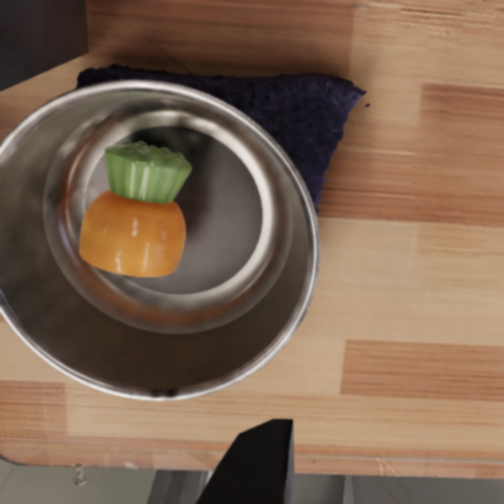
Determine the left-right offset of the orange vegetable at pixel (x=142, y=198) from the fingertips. left by 86 mm
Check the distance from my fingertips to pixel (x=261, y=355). 104 mm
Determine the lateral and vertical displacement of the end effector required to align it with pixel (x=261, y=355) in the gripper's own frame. left by 43 mm, down by 31 mm
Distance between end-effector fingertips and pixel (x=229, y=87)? 154 mm
